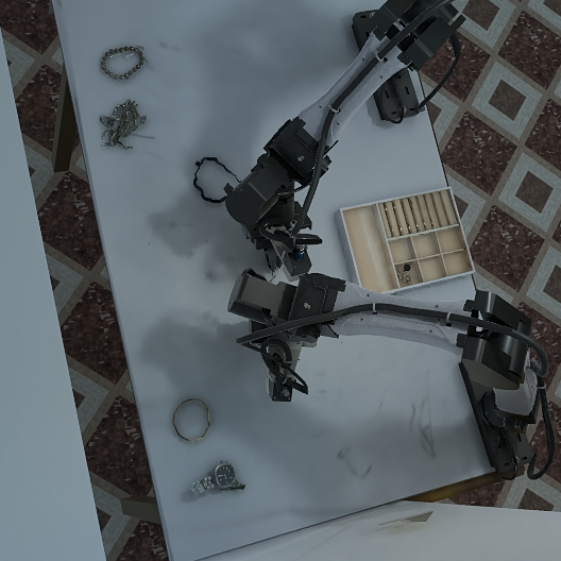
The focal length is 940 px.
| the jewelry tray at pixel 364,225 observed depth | 1.6 m |
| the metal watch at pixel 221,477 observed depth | 1.4 m |
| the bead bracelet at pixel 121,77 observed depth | 1.5 m |
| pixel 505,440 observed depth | 1.5 m |
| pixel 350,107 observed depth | 1.3 m |
